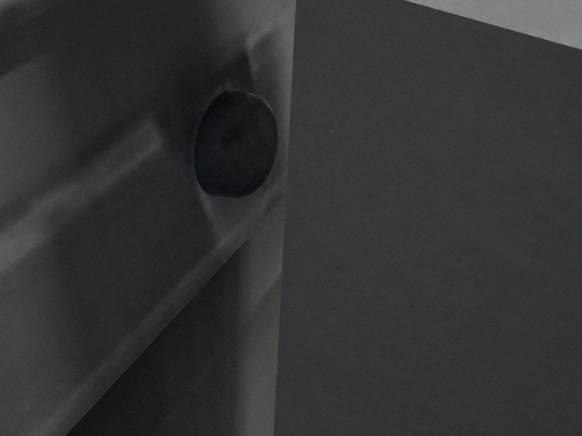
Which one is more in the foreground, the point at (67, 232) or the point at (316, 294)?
the point at (316, 294)
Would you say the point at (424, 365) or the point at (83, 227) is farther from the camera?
the point at (83, 227)
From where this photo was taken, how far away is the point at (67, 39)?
~21.7 centimeters
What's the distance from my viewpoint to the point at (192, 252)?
~30.6 centimeters
